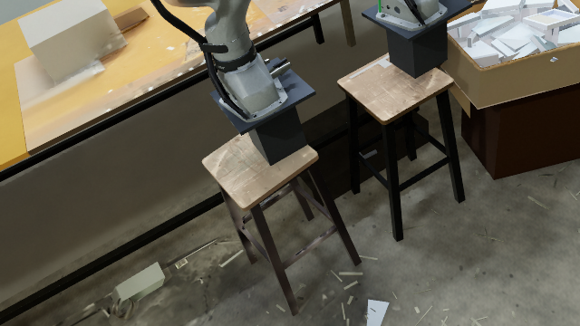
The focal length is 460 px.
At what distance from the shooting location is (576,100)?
5.582 ft

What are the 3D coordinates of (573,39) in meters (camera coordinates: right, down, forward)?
(0.933, -0.407, 1.528)

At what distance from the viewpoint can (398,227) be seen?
1.827m

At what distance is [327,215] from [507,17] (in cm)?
93.9

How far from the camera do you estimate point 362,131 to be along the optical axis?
7.112ft

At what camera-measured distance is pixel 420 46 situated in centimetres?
145.6

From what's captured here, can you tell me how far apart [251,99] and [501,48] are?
0.915 m

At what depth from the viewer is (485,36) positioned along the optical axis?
5.391 feet

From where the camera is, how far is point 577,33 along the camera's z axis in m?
1.544

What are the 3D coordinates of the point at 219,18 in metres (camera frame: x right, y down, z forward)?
(-0.172, -0.354, 1.137)

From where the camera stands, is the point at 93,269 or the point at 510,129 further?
the point at 93,269

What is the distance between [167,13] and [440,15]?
0.790 metres

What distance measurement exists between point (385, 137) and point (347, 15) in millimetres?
1433

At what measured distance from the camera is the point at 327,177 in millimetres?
2028

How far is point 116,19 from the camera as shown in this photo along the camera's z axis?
1.935 meters

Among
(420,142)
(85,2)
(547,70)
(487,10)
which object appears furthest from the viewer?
(420,142)

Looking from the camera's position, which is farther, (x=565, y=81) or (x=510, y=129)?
(x=510, y=129)
